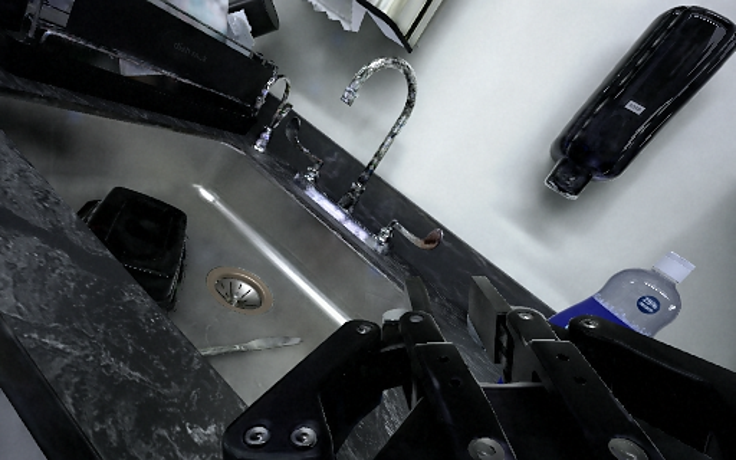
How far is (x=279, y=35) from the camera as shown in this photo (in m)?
0.826

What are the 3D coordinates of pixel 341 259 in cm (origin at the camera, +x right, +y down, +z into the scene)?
(-5.0, 5.5, 66.0)

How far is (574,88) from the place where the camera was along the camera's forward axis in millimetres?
614

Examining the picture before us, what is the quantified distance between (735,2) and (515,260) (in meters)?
0.503

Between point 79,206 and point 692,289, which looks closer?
point 79,206

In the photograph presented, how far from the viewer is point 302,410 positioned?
0.269 feet

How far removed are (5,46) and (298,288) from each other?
20.15 inches

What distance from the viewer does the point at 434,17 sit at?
68.0 cm

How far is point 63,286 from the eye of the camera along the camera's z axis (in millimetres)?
242

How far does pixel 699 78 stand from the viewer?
477mm

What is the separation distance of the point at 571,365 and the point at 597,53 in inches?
27.37

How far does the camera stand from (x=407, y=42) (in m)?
0.604

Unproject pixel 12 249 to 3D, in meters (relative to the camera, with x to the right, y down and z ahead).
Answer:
(-0.245, 0.013, 0.243)

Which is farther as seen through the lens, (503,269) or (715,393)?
(503,269)

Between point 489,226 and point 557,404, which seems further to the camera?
point 489,226

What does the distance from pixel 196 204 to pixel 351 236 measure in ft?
1.082

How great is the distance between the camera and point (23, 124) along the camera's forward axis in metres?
0.443

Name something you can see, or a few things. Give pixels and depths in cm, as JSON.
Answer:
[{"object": "steel knife", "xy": [262, 342], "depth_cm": 50.9}, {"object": "long black box", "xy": [48, 61], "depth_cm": 44.3}, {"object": "faucet spout", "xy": [350, 92], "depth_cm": 54.7}, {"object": "faucet handle", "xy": [434, 235], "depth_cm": 61.7}]
